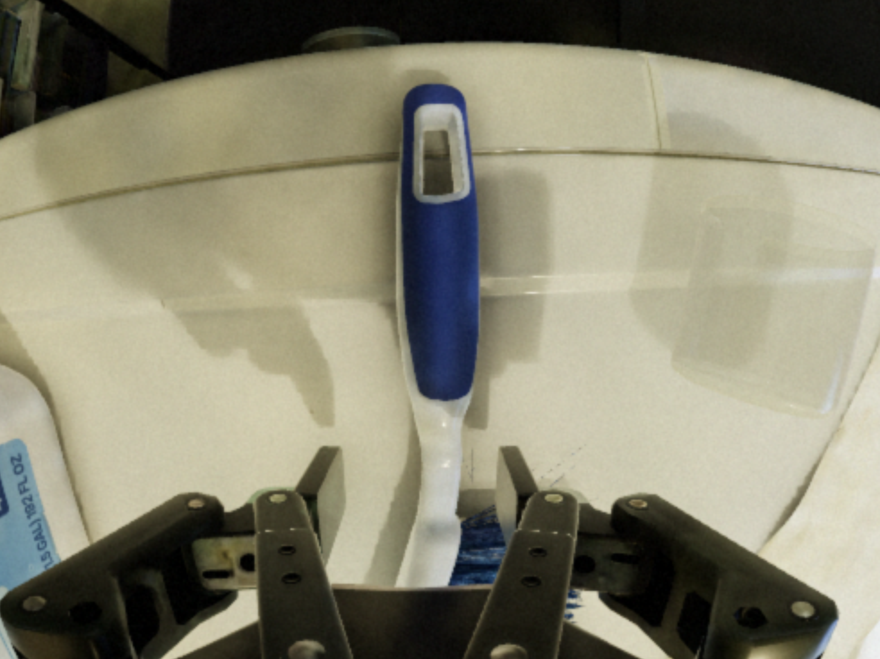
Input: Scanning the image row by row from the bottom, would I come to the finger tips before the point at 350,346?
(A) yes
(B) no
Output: A
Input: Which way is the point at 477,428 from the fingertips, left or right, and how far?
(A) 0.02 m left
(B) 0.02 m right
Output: B
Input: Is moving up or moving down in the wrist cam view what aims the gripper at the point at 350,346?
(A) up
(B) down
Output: A
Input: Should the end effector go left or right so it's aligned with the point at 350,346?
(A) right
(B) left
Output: B
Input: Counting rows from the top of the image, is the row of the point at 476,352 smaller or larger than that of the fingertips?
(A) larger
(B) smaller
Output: B
